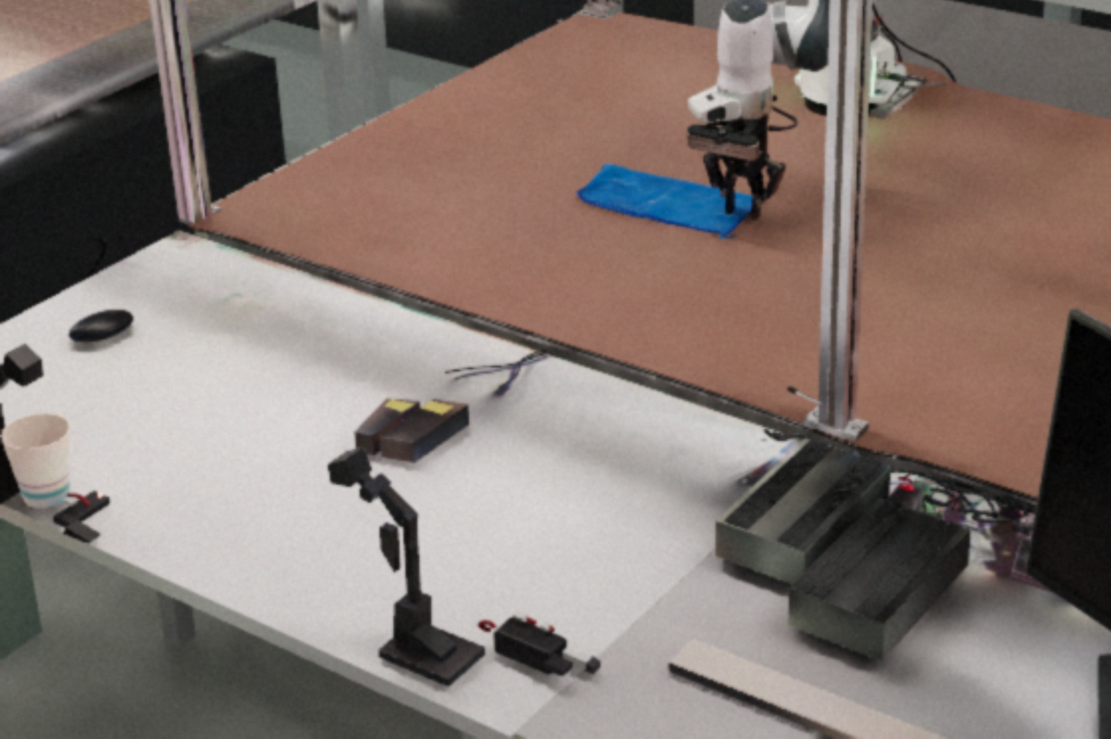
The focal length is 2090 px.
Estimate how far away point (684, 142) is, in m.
3.701
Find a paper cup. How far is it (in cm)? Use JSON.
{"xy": [46, 487], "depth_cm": 271.4}
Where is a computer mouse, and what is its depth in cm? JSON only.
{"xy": [112, 326], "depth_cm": 310.9}
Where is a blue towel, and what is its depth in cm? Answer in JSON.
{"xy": [633, 193], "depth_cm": 350.5}
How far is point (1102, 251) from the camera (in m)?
3.305
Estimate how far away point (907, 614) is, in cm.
244.1
